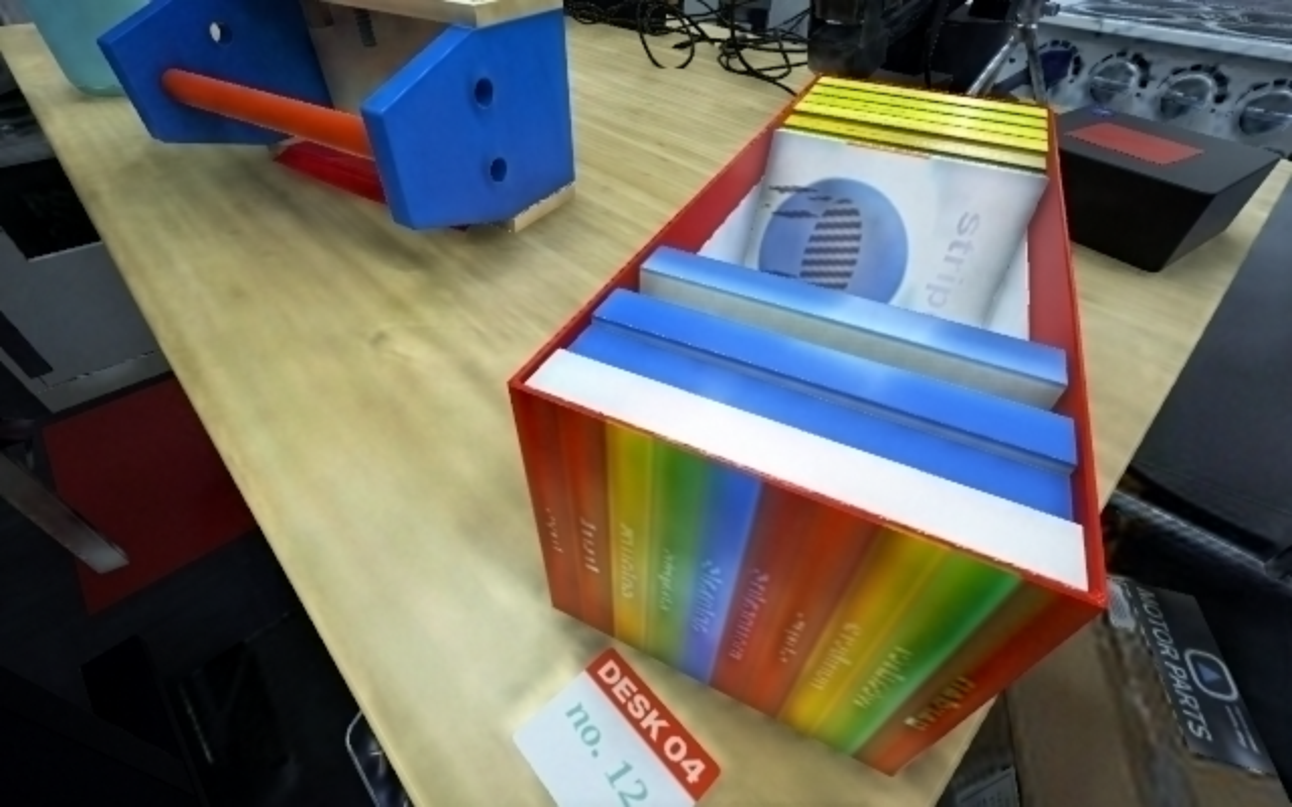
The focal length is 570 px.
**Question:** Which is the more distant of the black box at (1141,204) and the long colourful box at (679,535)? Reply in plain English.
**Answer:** Farther: the black box

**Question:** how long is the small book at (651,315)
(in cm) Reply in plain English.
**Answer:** 10.0 cm, roughly.

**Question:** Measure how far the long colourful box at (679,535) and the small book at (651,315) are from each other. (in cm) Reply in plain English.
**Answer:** Somewhere around 5.0 cm.

